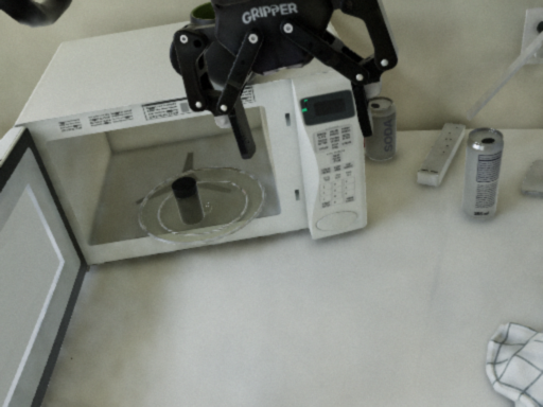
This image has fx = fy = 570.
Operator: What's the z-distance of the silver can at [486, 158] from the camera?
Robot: Approximately 930 millimetres.
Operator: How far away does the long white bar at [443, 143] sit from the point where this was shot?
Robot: Looks like 1175 millimetres.
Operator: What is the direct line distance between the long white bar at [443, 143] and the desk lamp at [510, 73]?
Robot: approx 229 millimetres
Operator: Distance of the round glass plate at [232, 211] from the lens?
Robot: 1017 millimetres.
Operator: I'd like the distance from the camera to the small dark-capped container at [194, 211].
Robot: About 983 millimetres from the camera.
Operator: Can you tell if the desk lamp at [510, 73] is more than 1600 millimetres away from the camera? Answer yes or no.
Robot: no
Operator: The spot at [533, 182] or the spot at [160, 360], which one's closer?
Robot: The spot at [160, 360] is nearer.
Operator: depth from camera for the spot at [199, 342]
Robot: That's 868 millimetres.
